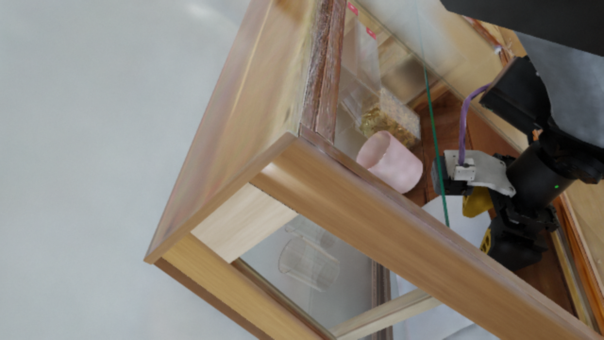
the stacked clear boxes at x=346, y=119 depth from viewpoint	69 cm.
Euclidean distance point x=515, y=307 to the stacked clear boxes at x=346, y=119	37 cm.
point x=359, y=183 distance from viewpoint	31 cm.
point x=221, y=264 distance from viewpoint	39 cm.
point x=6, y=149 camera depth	49 cm.
